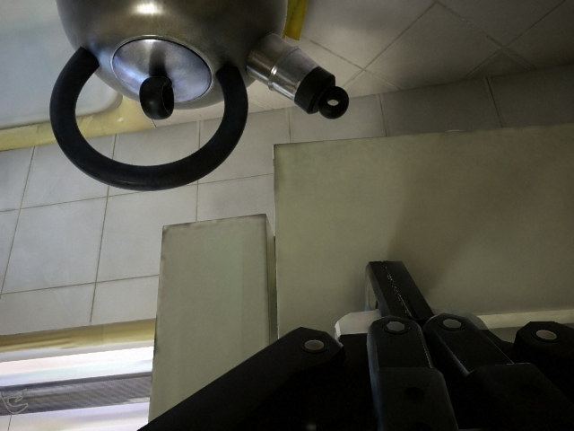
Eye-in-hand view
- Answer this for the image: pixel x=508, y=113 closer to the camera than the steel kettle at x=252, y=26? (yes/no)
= no
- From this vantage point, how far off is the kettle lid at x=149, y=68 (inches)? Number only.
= 17.0
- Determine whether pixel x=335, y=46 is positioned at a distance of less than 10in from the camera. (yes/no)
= no
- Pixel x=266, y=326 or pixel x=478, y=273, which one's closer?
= pixel x=478, y=273
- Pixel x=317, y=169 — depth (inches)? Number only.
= 8.1
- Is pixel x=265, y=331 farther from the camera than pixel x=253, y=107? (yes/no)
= no
